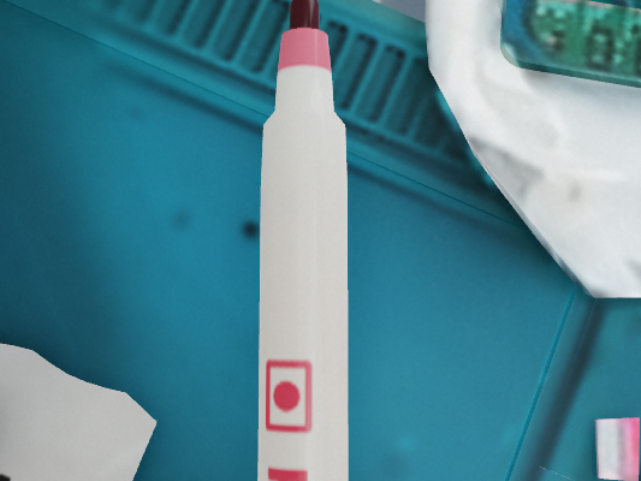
From where this photo was taken, how far away is point <627, 30>?
A. 74 mm B. 352 mm C. 34 mm D. 161 mm
Answer: D
Depth comparison between the white marker at <290, 162> and the small white-pink rectangle at <618, 467>: which is farther?
A. the small white-pink rectangle B. the white marker
Answer: A
Can you tell how far point <49, 283> is from the camera?
A. 260 mm B. 157 mm
Answer: B
If I'm looking through this camera, how far away is point <488, 185>?
A. 273 mm B. 96 mm C. 57 mm D. 162 mm
Answer: D
